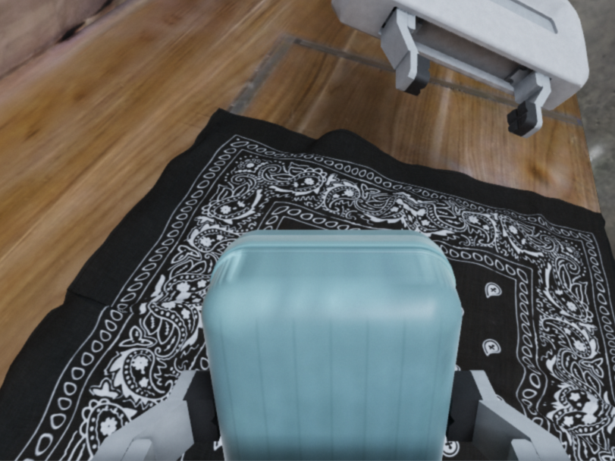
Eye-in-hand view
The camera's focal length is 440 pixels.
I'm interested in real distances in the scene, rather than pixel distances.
The point at column 123, row 77 and the point at column 543, row 59 sit about 0.499 meters from each other.
The camera is separated from the point at column 346, row 246 by 0.134 meters.
Along the camera's viewing axis, the point at column 244, row 410 is 0.124 meters out.
The point at column 412, row 437 is at a depth of 0.124 meters.
The distance between the lens and the point at column 123, row 77 is 0.601 meters.
